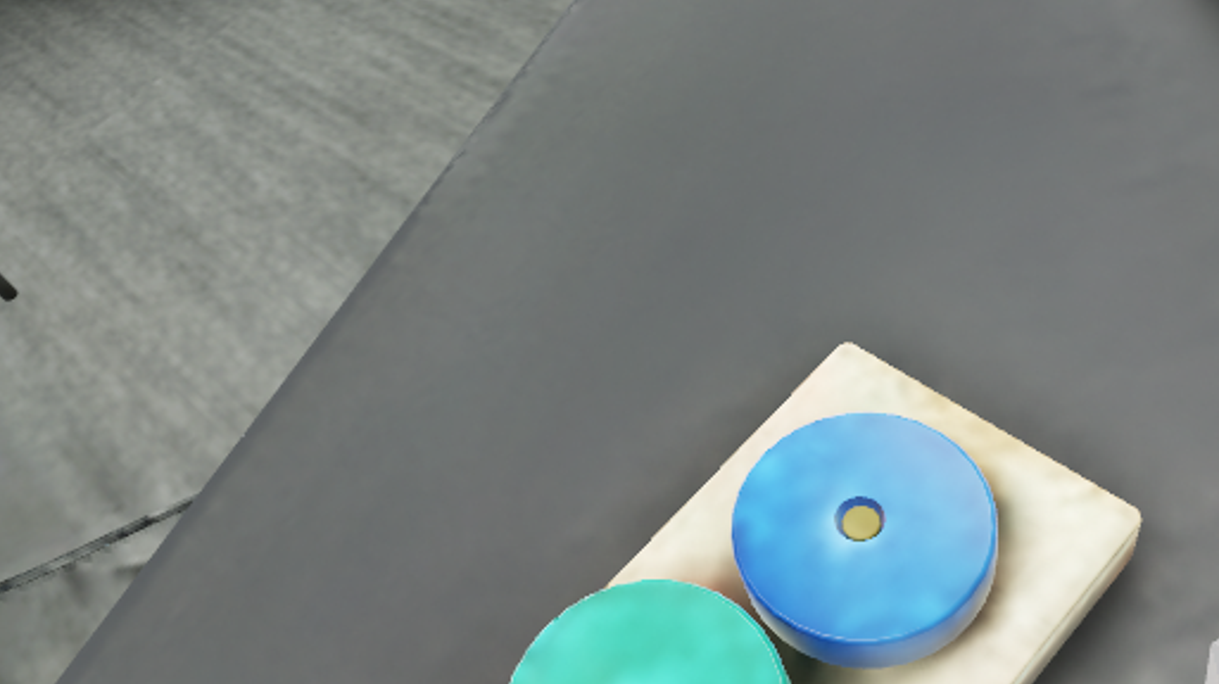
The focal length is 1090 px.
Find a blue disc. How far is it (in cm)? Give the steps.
Pixel: (782, 528)
Edges: (732, 540), (998, 540)
Size in the image = 998 - 732 = 266 px
Actual size ≈ 3.6 cm
Distance = focal length * actual size / size in the image = 1090 * 3.6 / 266 = 14.8 cm
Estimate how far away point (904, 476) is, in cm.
15.4
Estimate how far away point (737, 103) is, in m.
0.243
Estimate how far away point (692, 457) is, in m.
0.192
